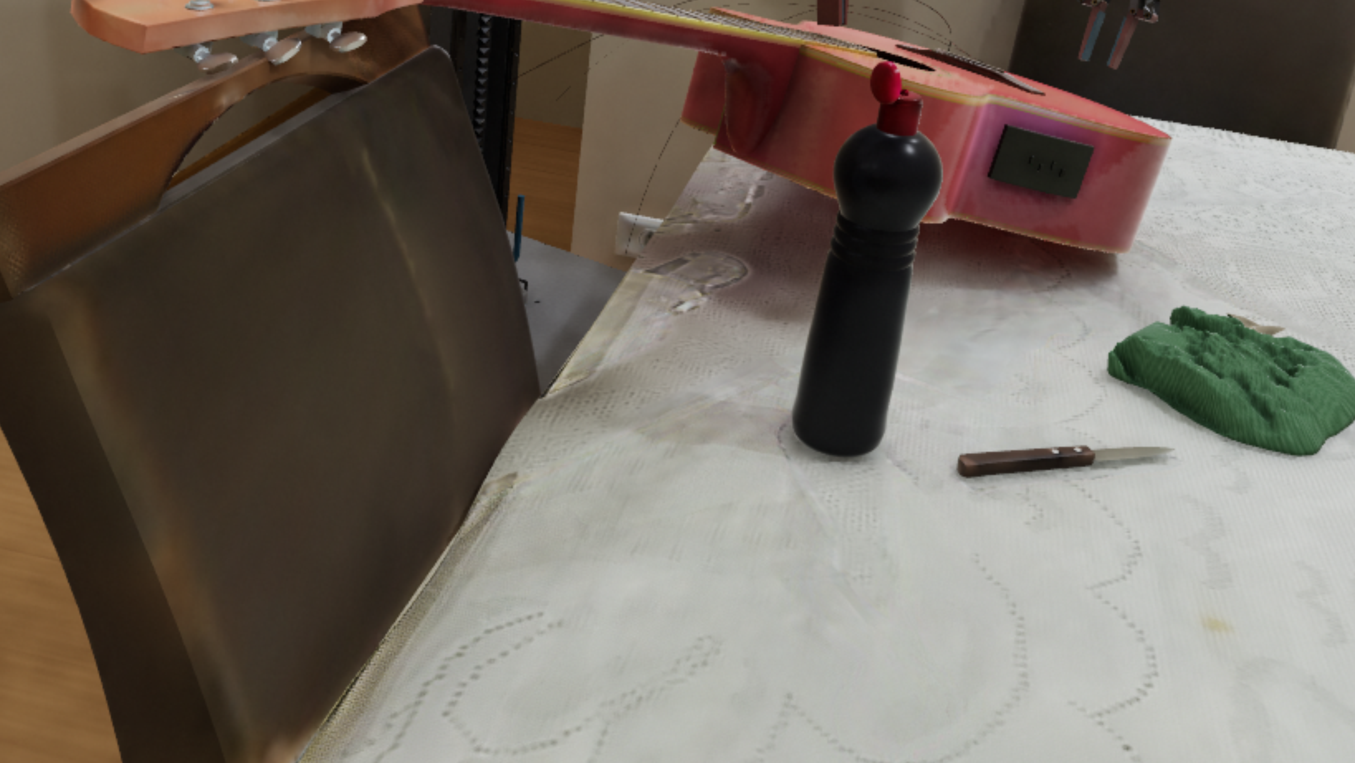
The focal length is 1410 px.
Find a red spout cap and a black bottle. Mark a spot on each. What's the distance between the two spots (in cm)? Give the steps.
Red spout cap: pixel (902, 101), depth ~ 86.6 cm
Black bottle: pixel (857, 318), depth ~ 91.2 cm
Gap in the image plane ~ 13.4 cm
Depth gap = 91.2 - 86.6 = 4.6 cm
Distance = sqrt(gap in the image plane**2 + depth gap**2) = sqrt(13.4**2 + 4.6**2) = 14.2 cm
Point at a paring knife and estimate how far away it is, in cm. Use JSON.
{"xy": [1029, 462], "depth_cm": 96.7}
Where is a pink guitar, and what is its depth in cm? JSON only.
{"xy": [1112, 167], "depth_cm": 122.5}
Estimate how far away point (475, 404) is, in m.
0.905
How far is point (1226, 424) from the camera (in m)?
1.051
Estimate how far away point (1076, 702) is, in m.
0.756
